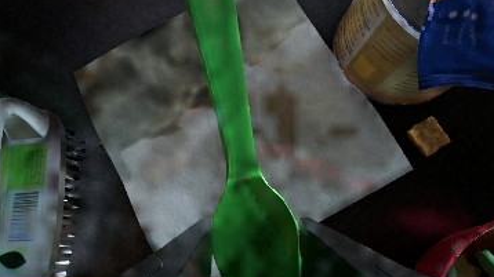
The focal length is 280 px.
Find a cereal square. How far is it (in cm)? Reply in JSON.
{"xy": [427, 128], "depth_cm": 17.8}
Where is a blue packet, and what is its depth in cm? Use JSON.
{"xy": [491, 57], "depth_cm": 11.4}
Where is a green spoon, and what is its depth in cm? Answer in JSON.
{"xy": [269, 237], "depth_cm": 10.9}
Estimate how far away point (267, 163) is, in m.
0.18
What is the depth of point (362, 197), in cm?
17.3
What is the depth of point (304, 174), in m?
0.18
